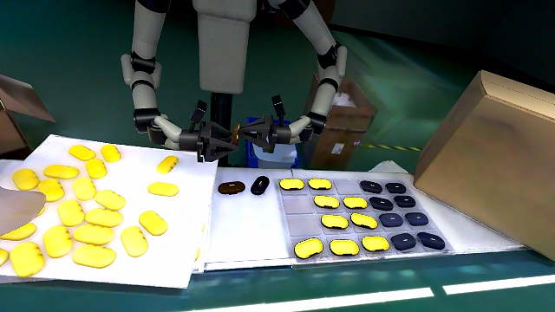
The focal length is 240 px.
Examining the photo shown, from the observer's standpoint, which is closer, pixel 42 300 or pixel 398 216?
pixel 42 300

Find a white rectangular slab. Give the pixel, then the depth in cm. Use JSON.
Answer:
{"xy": [122, 178], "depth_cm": 66.6}

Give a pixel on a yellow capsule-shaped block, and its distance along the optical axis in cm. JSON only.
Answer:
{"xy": [106, 259], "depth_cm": 49.5}

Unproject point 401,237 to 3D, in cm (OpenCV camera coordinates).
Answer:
(36.8, 24.2, 70.9)

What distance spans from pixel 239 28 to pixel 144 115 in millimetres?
444

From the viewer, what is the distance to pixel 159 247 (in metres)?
0.545

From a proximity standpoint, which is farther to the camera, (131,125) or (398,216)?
(131,125)

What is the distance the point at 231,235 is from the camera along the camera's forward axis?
0.631 metres

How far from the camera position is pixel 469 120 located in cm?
72.4

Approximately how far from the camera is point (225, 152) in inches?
24.32

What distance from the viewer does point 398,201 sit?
826mm

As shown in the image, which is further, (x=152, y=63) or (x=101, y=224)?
(x=152, y=63)

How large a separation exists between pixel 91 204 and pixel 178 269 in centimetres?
28.6

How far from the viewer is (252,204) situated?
0.718m

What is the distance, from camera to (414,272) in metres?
0.654

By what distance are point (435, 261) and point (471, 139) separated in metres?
0.388

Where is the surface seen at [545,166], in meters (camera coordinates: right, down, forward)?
(0.758, 0.031, 0.672)

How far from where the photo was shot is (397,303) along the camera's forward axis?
58.1cm

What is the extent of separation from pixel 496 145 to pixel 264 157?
1300 millimetres
